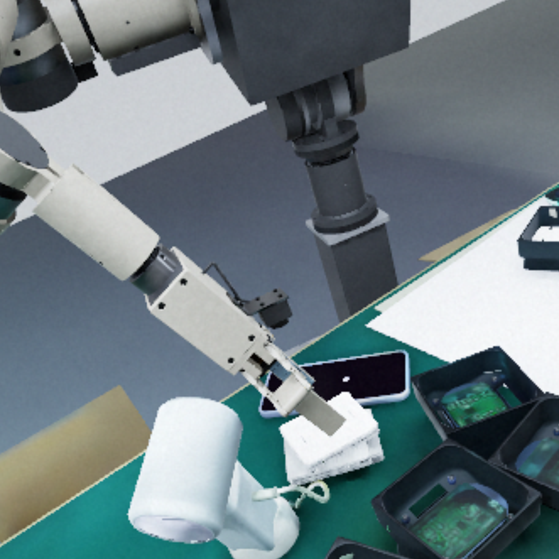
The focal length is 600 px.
How far is the white handheld fan near x=169, y=500 located from pixel x=31, y=455, in millimetres?
Answer: 777 mm
Compare the depth of pixel x=453, y=392 and the white handheld fan near x=169, y=500; which is closer to the camera?
Answer: The white handheld fan near x=169, y=500
Of the two, pixel x=34, y=164 and pixel x=31, y=455, which one is farther back?
Answer: Pixel x=31, y=455
How far does pixel x=328, y=443 sit from pixel x=453, y=392, in millimetres?
Answer: 133 mm
how far behind pixel x=249, y=455, depth-wise, is pixel x=189, y=0, in millimetres?
Answer: 279 mm
Depth to pixel x=328, y=443, please. Measure in millimetres.
Answer: 528 mm
Tell me the distance from the viewpoint to pixel x=308, y=385. Measure in millimetres.
Answer: 443 mm
